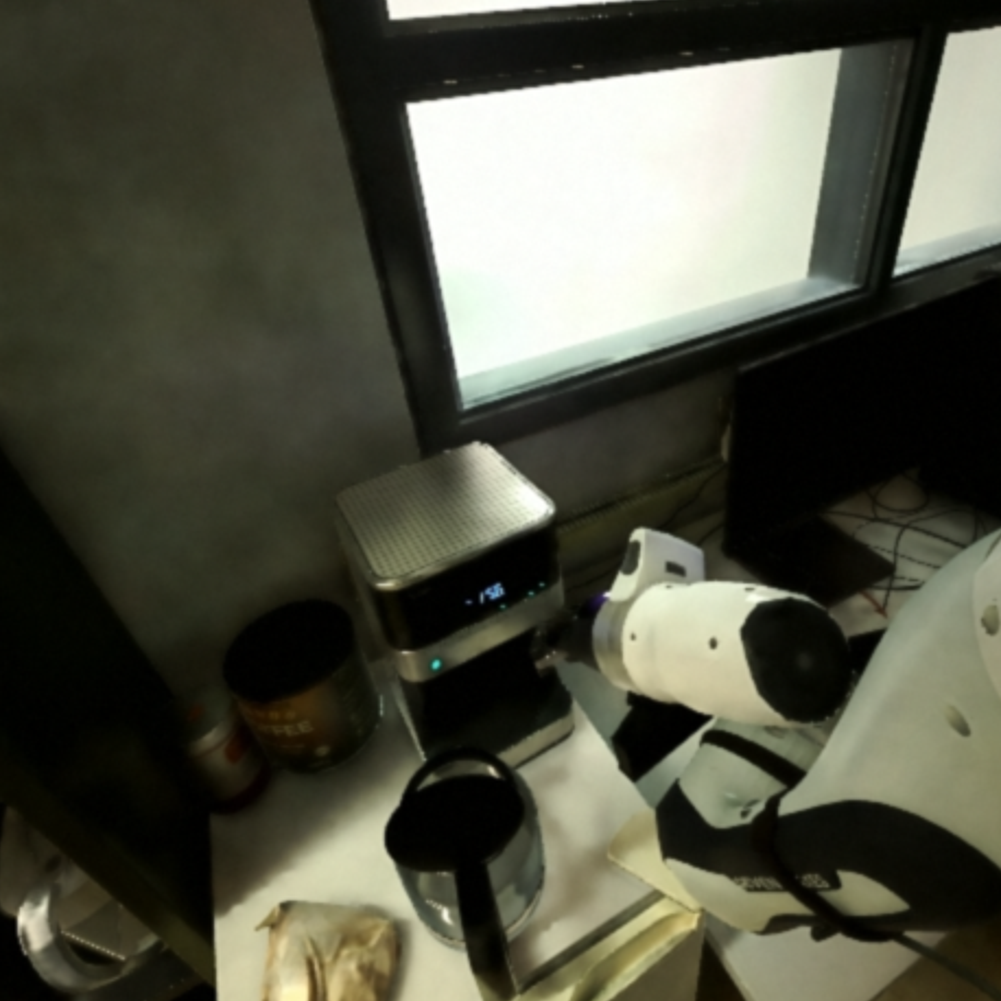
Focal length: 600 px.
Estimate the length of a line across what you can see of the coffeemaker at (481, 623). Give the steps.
Real size ≈ 40.2 cm
Opposite edges: (424, 456), (529, 760)
Size in the image = sqrt((529 - 424)^2 + (760 - 456)^2) = 322 px
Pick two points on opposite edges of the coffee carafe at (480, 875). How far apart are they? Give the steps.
Real size ≈ 13.4 cm
Opposite edges: (415, 908), (544, 844)
Size in the image = sqrt((544 - 415)^2 + (908 - 844)^2) = 144 px
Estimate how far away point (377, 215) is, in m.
0.777
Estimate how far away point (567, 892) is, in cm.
64.2
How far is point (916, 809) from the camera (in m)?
0.215
